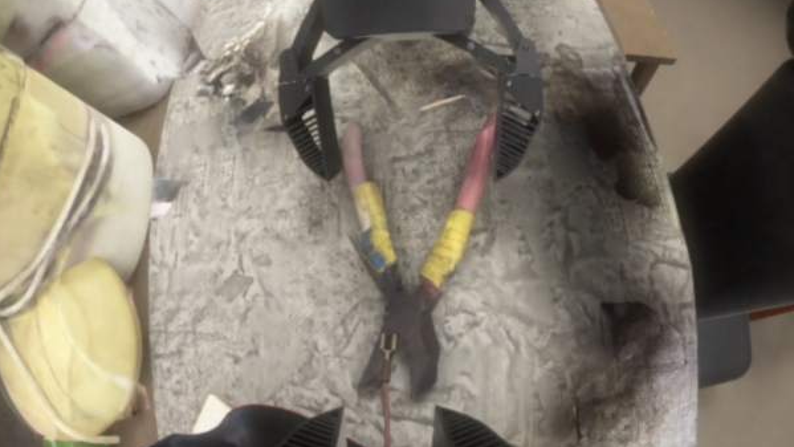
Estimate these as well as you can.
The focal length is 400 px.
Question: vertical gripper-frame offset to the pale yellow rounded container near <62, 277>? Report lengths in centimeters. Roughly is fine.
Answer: up by 3

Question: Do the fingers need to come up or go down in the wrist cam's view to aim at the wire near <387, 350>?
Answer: up

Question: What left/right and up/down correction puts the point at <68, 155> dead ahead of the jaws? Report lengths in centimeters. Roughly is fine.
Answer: left by 23; up by 12

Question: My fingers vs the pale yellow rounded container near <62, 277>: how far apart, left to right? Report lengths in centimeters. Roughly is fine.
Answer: left by 24

